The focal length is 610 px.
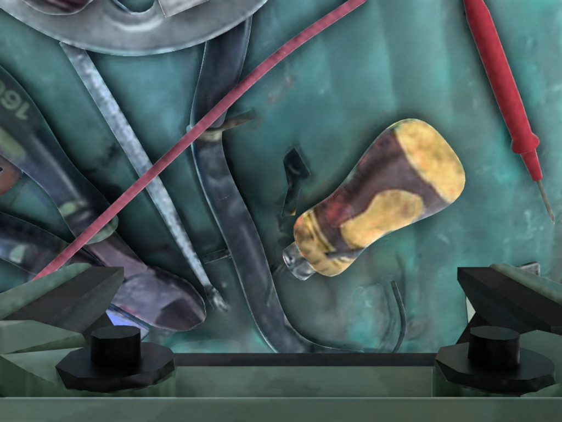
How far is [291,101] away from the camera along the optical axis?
0.219 metres

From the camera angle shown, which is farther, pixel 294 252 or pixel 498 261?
pixel 498 261

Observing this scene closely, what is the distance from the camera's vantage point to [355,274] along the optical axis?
0.257 metres

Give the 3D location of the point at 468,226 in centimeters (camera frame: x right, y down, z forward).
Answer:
(7.8, 0.6, 25.3)

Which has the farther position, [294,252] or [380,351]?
[380,351]

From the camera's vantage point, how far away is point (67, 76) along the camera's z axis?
0.205 metres

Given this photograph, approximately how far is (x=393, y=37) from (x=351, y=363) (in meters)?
0.164

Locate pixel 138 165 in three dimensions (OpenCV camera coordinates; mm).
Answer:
(-51, -16, 219)

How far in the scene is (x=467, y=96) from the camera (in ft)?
0.745

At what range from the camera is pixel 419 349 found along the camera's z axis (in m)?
0.280

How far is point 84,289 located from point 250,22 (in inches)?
4.56

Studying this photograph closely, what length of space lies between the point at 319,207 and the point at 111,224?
7.6 cm

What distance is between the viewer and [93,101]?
210mm

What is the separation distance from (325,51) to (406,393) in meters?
0.167

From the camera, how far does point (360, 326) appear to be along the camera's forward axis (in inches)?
10.61

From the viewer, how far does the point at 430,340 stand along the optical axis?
0.278 metres

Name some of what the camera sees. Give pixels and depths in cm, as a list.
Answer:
- red probe (502, 70): 21.5 cm
- dark narrow bar (218, 255): 23.9 cm

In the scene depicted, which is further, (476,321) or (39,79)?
(39,79)
